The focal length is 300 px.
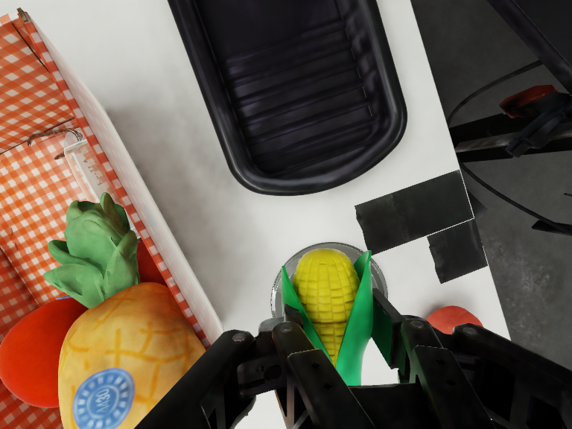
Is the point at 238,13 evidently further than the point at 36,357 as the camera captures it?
Yes

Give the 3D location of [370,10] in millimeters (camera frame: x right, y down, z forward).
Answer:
(66, -159, 237)

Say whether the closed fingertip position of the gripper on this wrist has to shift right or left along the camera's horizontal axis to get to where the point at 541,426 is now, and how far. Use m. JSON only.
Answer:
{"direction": "right", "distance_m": 0.057}

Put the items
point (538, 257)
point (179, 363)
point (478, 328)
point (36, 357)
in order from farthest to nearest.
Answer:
point (538, 257)
point (36, 357)
point (179, 363)
point (478, 328)

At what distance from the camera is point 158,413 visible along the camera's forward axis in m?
0.078

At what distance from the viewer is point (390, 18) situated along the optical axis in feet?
0.880

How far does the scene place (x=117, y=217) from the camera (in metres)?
0.211

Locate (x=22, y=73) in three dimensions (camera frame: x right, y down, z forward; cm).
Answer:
(-16.3, -8.7, 18.8)

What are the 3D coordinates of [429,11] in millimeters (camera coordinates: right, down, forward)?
(478, -676, 1015)

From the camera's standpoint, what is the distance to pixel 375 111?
26.7cm

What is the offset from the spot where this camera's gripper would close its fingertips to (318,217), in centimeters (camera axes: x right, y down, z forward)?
(0.6, -4.7, 11.5)

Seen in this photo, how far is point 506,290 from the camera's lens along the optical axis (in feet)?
3.750

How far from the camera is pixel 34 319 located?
0.662 ft

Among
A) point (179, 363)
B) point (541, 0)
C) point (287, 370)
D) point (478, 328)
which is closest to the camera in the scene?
point (287, 370)

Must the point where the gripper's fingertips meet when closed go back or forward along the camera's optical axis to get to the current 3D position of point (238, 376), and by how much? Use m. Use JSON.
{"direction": "back", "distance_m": 0.060}

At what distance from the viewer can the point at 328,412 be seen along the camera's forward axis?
7.3cm

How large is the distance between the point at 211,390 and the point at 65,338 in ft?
0.446

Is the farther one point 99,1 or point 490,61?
point 490,61

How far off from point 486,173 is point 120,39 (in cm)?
119.6

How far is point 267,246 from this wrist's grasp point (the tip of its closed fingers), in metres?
0.123

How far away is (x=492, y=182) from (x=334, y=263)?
120.1cm

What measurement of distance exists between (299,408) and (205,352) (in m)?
0.035

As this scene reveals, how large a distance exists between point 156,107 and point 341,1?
0.181 metres

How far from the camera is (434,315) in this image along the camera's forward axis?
0.279m

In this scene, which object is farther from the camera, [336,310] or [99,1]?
[99,1]

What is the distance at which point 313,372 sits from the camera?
0.087 metres

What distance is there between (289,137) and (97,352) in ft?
0.674
